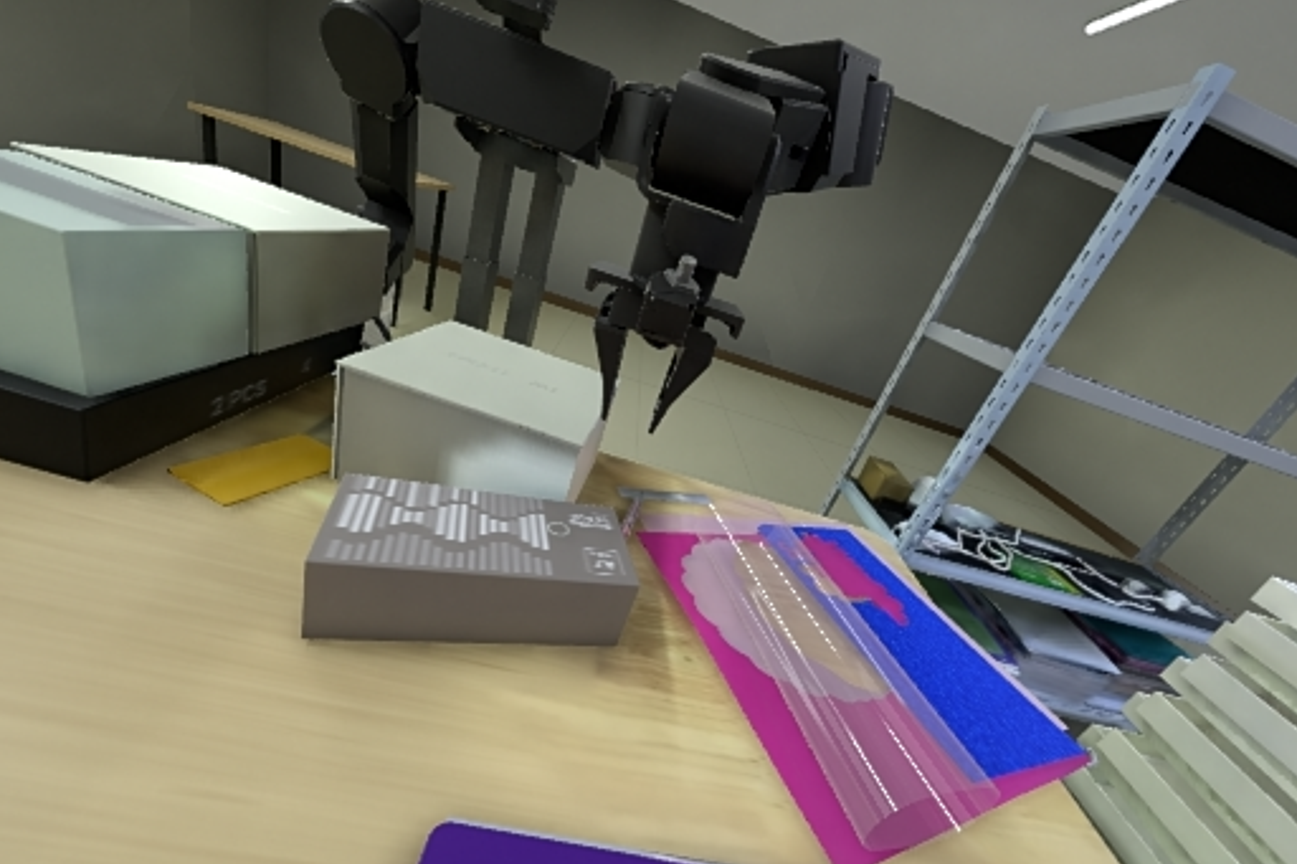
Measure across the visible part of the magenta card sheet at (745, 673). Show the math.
True span ≈ 29.3 cm
Endpoints: (649, 532), (876, 863)
Apparent span = sqrt((876 - 649)^2 + (863 - 532)^2) = 401 px
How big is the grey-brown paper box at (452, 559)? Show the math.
True span ≈ 19.0 cm
Endpoints: (307, 556), (633, 564)
Apparent span = sqrt((633 - 307)^2 + (564 - 556)^2) = 326 px
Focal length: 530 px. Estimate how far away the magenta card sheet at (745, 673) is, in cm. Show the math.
Distance from the camera = focal length * true span / apparent span = 530 * 29.3 / 401 = 38.7 cm
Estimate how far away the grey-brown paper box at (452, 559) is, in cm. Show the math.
Distance from the camera = focal length * true span / apparent span = 530 * 19.0 / 326 = 30.9 cm
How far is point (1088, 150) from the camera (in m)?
1.22
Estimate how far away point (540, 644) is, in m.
0.35
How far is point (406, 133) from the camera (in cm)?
83.9
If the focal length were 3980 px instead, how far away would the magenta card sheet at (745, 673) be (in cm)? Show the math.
Distance from the camera = focal length * true span / apparent span = 3980 * 29.3 / 401 = 290.8 cm
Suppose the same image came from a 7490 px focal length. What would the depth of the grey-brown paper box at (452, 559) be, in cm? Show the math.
Distance from the camera = focal length * true span / apparent span = 7490 * 19.0 / 326 = 436.5 cm
